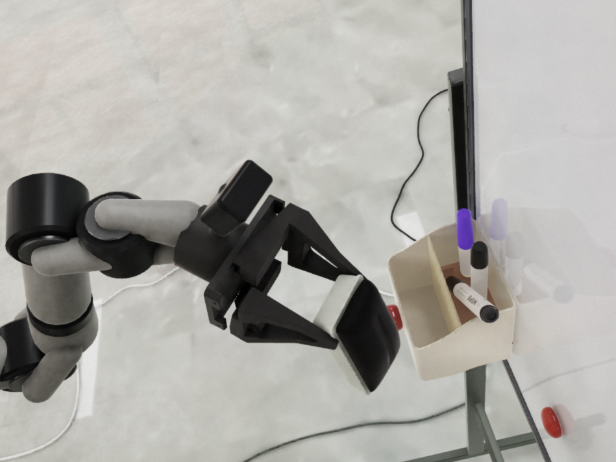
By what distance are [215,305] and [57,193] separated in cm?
15.8

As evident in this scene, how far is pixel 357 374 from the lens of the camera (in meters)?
0.460

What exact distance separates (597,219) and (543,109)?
0.074m

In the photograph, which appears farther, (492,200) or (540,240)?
(492,200)

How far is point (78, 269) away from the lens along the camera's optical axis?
436 millimetres

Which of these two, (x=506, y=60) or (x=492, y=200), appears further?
(x=492, y=200)

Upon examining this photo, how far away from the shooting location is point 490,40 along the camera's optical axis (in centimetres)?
38.9

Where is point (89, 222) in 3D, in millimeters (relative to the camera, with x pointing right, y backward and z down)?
(-168, -427, -6)

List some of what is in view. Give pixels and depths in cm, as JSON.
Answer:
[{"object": "dark metal board stand", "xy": [472, 376], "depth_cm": 95.4}, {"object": "white marker pen", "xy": [484, 310], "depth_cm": 49.2}, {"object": "whiteboard eraser", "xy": [363, 342], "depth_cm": 42.3}]

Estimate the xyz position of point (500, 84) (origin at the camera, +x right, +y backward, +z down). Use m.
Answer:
(0.136, -0.395, -0.103)

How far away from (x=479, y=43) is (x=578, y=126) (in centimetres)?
15.2

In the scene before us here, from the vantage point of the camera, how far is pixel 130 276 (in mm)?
459

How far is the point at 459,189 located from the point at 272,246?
0.258 meters

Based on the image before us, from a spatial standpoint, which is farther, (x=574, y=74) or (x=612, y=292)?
(x=612, y=292)

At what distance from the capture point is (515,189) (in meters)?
0.428

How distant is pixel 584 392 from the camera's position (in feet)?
1.318

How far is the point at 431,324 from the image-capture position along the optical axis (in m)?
0.648

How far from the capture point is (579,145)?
0.969ft
